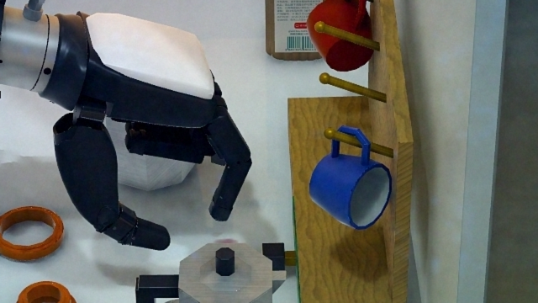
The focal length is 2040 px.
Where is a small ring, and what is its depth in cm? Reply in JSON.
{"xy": [44, 289], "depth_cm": 142.9}
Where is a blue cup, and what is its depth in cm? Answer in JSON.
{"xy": [352, 200], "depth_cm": 137.8}
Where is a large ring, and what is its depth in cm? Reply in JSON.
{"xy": [48, 247], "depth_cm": 147.5}
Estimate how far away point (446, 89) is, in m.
1.240
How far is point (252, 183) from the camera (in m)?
1.544
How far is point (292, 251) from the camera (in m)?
1.453
